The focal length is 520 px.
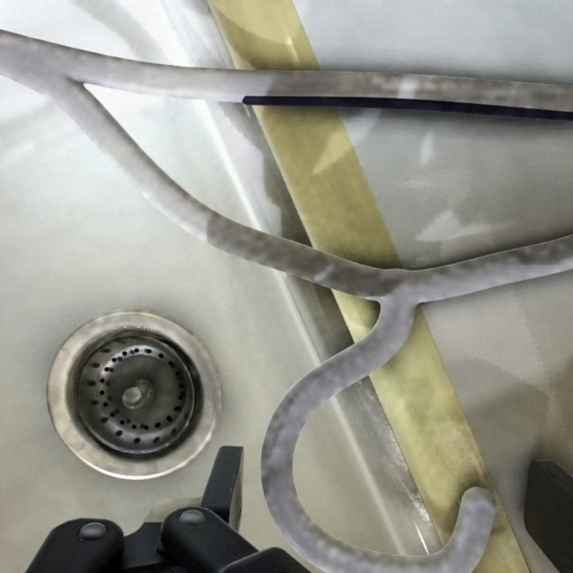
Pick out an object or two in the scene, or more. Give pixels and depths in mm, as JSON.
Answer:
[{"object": "sink drain strainer", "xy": [121, 408], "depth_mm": 361}, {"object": "white hanger", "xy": [50, 77], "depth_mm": 136}]

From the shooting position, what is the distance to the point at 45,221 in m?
0.324

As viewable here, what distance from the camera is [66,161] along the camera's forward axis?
0.319 meters

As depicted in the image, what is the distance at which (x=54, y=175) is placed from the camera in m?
0.320

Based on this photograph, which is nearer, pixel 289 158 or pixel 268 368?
pixel 289 158

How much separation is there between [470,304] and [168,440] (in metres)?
0.258

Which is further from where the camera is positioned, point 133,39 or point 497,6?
point 133,39

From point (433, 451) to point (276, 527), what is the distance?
0.729 feet

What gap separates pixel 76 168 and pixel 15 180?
39mm

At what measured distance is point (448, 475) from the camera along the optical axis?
160 mm

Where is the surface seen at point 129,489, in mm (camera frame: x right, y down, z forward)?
(-104, 135, 348)

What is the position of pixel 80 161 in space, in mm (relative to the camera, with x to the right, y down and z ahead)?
(-126, -76, 319)

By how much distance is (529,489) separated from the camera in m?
0.151

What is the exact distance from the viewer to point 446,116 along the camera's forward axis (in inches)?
5.68

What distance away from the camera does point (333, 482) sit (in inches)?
13.13

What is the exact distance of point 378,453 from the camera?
0.177 metres

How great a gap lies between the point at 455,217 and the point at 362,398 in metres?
0.066

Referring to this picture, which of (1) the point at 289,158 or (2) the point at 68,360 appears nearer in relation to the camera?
(1) the point at 289,158
